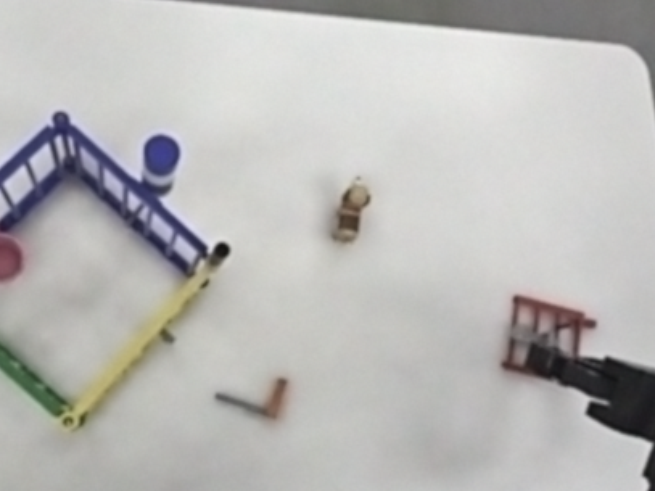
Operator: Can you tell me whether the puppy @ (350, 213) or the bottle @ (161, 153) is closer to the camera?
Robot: bottle
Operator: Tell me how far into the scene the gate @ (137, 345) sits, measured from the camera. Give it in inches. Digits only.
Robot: 18.0
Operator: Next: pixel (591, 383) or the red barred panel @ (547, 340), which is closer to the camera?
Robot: pixel (591, 383)
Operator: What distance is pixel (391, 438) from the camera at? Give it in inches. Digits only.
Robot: 24.4
